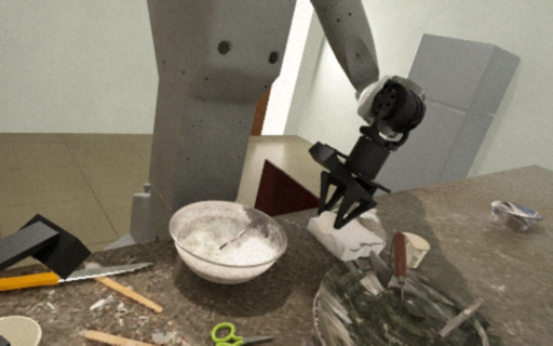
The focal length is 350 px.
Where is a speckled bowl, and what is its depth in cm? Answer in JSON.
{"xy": [205, 269], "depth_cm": 47.6}
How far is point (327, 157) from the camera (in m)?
0.506
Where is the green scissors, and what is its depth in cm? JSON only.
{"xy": [219, 342], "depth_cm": 41.4}
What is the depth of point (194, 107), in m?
0.730
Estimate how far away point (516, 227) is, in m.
0.994
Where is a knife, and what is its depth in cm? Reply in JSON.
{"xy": [10, 284], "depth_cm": 41.5}
